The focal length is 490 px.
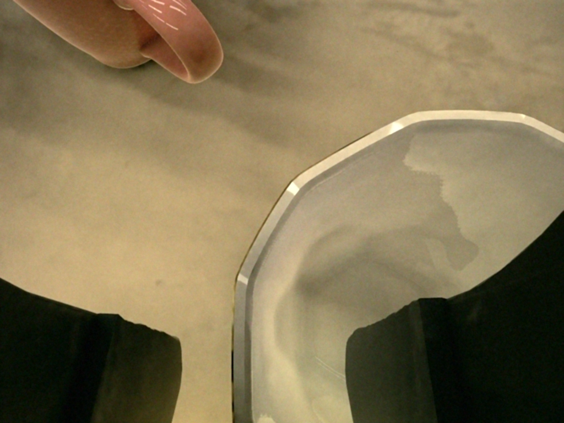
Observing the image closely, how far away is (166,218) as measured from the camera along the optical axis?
7.75 inches

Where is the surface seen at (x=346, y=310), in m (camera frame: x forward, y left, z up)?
(0.183, -0.024, -0.037)

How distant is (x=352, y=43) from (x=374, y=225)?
0.089m

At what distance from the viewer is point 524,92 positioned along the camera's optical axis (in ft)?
0.683

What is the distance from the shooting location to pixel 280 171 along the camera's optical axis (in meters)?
0.201

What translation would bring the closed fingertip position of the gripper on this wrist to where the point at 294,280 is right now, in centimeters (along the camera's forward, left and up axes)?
(7.2, -0.8, -0.1)

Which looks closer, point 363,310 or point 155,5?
point 155,5

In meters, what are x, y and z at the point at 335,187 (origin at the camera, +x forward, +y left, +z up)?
(0.098, -0.011, 0.005)

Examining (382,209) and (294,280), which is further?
(294,280)

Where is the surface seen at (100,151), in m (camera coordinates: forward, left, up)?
(0.201, 0.075, 0.025)

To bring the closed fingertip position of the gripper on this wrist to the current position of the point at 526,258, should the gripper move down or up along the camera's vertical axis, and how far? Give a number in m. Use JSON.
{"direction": "up", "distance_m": 0.020}

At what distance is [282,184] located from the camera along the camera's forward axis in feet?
0.656

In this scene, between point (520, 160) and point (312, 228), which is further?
point (312, 228)

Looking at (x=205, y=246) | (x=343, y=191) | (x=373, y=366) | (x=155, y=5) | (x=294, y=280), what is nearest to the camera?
(x=373, y=366)

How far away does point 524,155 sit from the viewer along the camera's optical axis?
0.304ft

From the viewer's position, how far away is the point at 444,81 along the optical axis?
20.8 centimetres

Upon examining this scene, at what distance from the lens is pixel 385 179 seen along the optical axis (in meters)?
0.116

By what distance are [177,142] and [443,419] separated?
172mm

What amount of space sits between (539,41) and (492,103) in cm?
3.7

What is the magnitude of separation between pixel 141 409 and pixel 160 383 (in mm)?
11

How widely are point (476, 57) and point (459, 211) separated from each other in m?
0.107

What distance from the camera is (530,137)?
0.284 ft

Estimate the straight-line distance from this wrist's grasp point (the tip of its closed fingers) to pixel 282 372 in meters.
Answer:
0.048

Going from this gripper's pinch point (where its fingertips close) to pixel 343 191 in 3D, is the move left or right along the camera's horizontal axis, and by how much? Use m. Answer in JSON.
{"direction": "right", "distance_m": 0.017}

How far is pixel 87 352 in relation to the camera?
0.062 m

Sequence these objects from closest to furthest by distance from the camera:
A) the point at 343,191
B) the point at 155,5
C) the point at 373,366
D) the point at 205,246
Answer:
the point at 373,366
the point at 343,191
the point at 155,5
the point at 205,246

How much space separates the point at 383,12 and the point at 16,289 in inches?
8.06
